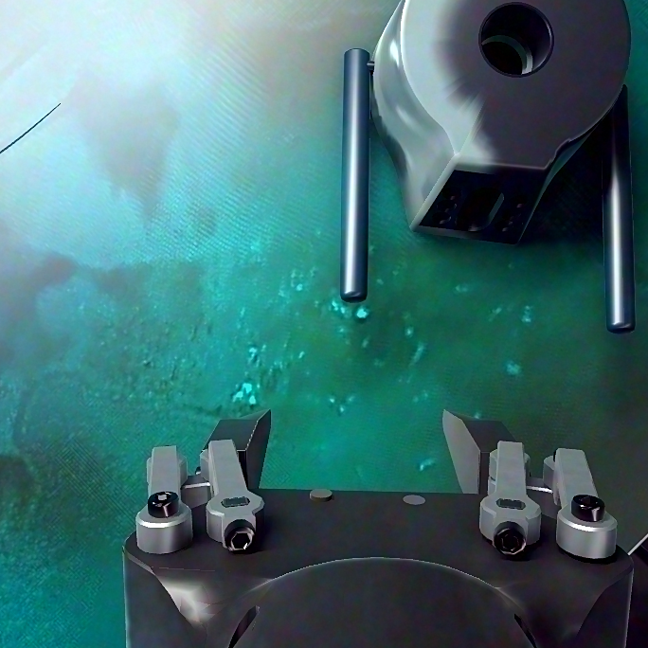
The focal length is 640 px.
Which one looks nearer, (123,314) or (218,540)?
(218,540)

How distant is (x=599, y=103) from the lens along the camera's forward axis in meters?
0.30

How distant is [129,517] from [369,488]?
5.19 inches

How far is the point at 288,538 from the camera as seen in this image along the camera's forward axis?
0.12 metres

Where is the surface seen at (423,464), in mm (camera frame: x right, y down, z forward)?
(55, 78, 355)

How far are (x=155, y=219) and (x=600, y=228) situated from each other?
24.8cm

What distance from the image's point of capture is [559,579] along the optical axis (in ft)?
0.36

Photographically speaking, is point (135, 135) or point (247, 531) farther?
point (135, 135)

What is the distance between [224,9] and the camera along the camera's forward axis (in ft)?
1.17

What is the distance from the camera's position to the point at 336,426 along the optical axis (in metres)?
0.35

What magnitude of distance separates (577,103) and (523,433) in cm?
17.3

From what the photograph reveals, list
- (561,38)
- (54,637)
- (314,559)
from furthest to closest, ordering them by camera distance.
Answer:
(54,637) > (561,38) > (314,559)

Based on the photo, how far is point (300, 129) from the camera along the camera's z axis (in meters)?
0.36

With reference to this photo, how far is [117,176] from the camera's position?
353mm

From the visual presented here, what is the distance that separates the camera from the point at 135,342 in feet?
1.15

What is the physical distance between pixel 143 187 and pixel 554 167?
21.5 centimetres

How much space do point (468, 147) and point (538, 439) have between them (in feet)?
0.54

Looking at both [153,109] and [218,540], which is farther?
[153,109]

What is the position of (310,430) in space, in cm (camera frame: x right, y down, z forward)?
(-0.8, 5.9, 35.4)

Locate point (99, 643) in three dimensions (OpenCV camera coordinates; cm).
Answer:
(-12.2, 17.3, 34.7)

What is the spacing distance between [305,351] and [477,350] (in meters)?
0.10

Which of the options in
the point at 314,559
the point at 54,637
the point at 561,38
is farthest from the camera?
the point at 54,637

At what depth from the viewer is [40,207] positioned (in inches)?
13.83
